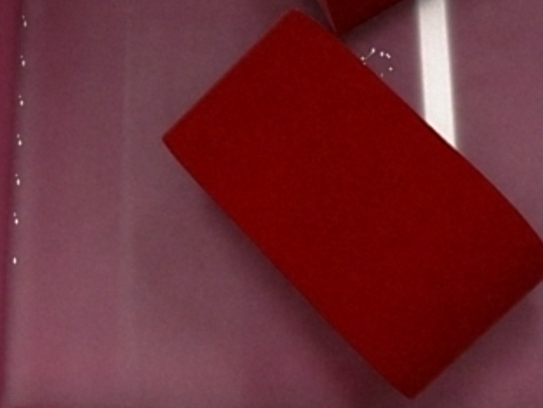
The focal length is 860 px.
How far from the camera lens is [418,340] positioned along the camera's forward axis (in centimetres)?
13.3

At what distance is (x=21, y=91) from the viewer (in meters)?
0.20

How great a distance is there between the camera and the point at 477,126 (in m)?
0.17

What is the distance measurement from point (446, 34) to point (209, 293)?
72mm

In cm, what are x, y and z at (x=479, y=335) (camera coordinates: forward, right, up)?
(14.1, 3.3, -2.1)

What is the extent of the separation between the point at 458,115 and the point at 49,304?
9.5 cm

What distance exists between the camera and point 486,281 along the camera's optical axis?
5.24 inches

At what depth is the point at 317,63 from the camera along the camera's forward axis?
0.454 ft

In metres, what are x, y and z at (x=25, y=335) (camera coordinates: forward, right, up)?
(0.186, -0.054, -0.029)

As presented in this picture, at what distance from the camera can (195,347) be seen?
17.8 centimetres

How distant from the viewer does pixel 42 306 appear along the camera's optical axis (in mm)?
186

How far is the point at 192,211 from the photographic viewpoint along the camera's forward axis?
18.3 cm

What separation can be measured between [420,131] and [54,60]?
0.10 metres
